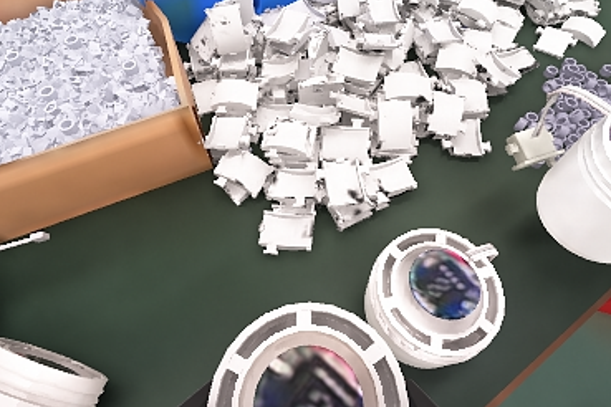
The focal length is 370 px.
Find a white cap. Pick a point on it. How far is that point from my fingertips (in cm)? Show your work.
Where the fingertips would meet: at (309, 395), depth ≈ 10.6 cm
White cap: at (338, 148), depth ≈ 23.3 cm
Ahead = object depth - fingertip depth = 23.3 - 10.6 = 12.7 cm
Right of the fingertips ≈ 1.7 cm
Down from the fingertips ≈ -8.9 cm
Total distance = sqrt(ahead^2 + right^2 + down^2) = sqrt(12.7^2 + 1.7^2 + (-8.9)^2) = 15.6 cm
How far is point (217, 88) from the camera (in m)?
0.249
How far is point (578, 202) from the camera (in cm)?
14.9
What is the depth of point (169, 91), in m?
0.211
